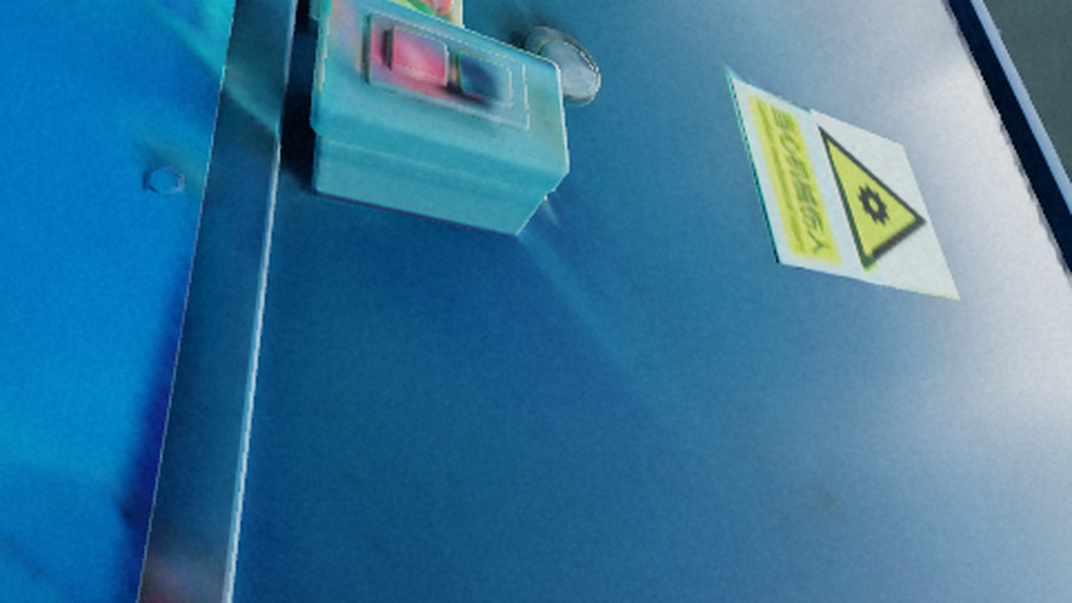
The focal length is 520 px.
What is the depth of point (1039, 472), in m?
0.39
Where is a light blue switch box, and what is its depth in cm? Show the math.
Position in the image: (392, 139)
Edge pixels: (314, 87), (566, 135)
Apparent span = √((566 − 314)² + (135 − 87)²) = 257 px
True span ≈ 9.4 cm
Distance from the camera = focal length × true span ÷ apparent span = 520 × 9.4 ÷ 257 = 19.0 cm
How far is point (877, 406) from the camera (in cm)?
32.8
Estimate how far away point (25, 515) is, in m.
0.13
